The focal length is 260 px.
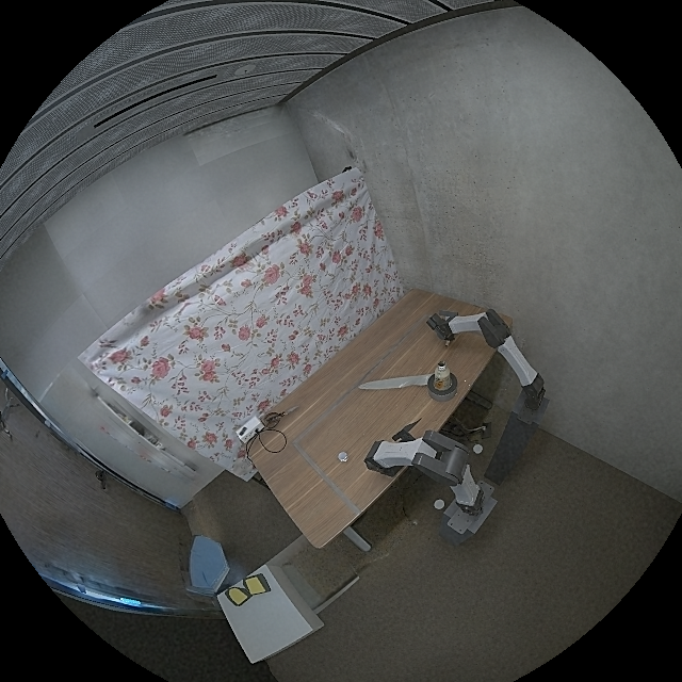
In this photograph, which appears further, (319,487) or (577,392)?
(577,392)

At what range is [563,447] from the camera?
1.314 m

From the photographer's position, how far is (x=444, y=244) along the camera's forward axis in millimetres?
1355

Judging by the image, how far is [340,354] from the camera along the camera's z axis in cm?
150.0

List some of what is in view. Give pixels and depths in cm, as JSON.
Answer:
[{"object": "large white box", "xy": [274, 603], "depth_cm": 99.6}, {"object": "gray duct tape", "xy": [394, 382], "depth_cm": 121.6}, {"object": "blue bin", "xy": [216, 569], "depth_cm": 104.4}]

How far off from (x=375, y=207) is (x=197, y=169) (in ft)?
3.862

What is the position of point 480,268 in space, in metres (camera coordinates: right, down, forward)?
(0.761, -0.400, 1.265)

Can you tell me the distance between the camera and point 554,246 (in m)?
0.851

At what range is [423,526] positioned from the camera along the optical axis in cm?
133.7

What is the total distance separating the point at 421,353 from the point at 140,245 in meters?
1.729

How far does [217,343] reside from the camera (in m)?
1.025

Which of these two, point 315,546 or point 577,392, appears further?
point 577,392

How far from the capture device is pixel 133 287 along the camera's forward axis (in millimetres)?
1223

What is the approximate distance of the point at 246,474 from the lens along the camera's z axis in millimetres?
1342

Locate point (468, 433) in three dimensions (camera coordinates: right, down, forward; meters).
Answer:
(0.950, 0.688, 1.725)

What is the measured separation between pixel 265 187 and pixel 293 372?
1269 mm

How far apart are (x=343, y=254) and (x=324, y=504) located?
1.188m
